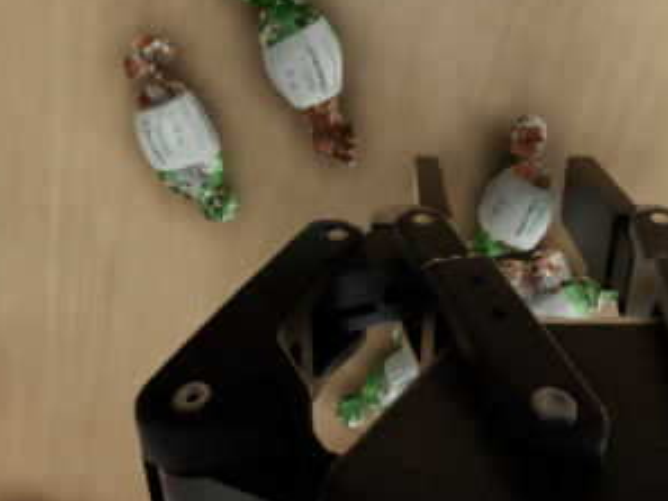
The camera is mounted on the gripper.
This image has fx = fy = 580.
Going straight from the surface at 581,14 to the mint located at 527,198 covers 5.5 cm.
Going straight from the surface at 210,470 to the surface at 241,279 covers 12.6 cm.
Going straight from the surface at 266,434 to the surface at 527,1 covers 13.3 cm.
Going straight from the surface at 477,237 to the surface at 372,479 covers 12.7 cm.
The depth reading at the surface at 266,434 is 8.2 cm.
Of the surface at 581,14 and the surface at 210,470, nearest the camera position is the surface at 210,470.
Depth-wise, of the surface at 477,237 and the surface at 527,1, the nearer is the surface at 527,1.
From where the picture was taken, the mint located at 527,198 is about 16.7 cm away.
